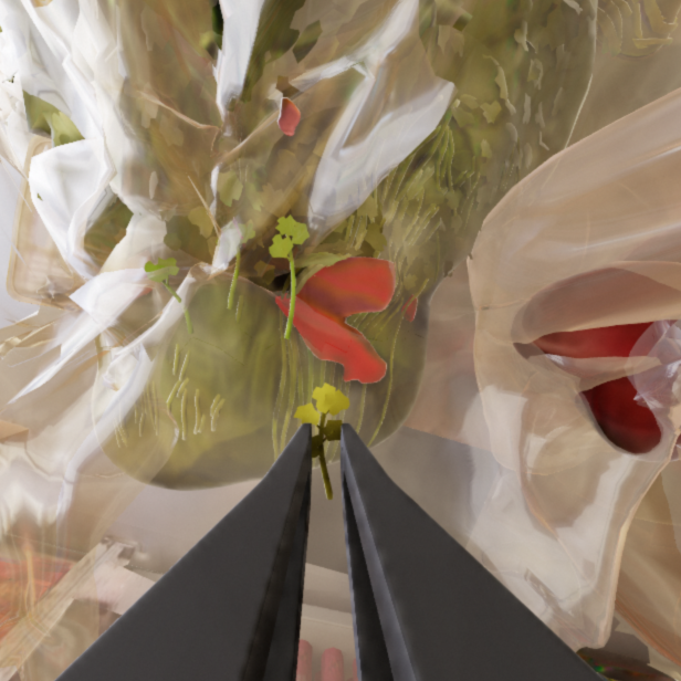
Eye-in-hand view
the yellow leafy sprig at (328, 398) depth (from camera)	3.2 in
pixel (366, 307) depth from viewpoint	5.3 in
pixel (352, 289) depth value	5.1 in
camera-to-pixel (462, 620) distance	1.0 in
